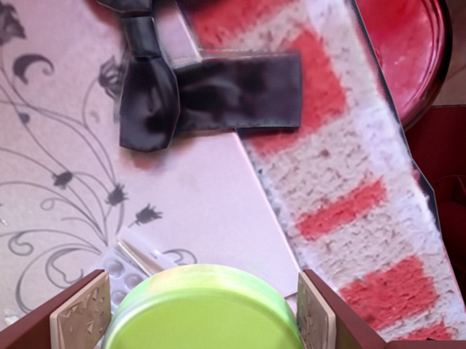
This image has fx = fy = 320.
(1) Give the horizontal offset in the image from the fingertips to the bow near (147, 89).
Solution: left by 4.4 centimetres
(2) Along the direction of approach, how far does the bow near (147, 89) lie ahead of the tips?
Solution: 10.4 centimetres
